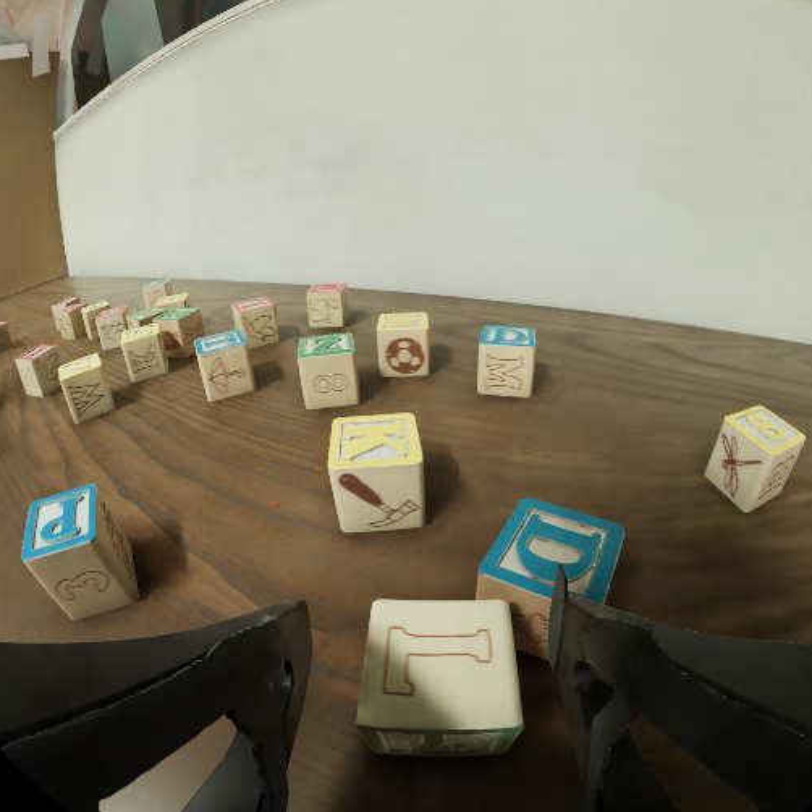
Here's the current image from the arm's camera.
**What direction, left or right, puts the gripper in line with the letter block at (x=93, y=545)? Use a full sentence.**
To reach the letter block at (x=93, y=545), the hand has to go left.

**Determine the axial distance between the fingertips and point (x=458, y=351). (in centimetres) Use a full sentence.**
To be level with point (x=458, y=351), the gripper must still advance 21.1 centimetres.

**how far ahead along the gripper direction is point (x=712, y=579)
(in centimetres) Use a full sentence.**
Along the gripper's pointing direction, point (x=712, y=579) lies ahead of the fingertips by 3.3 centimetres.

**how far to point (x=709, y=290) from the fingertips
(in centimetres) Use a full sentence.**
Point (x=709, y=290) sits 36.8 centimetres from the gripper's fingertips.

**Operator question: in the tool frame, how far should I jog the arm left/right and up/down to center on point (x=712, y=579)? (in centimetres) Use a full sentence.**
To center point (x=712, y=579) on the tool axis, the gripper moves 9.3 centimetres right and 2.1 centimetres down.

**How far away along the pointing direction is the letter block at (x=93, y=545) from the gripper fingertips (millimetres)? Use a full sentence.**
The approach depth from the fingertips to the letter block at (x=93, y=545) is about 11 millimetres.

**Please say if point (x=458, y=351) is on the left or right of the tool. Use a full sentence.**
Horizontally, point (x=458, y=351) is offset from the gripper to the right.

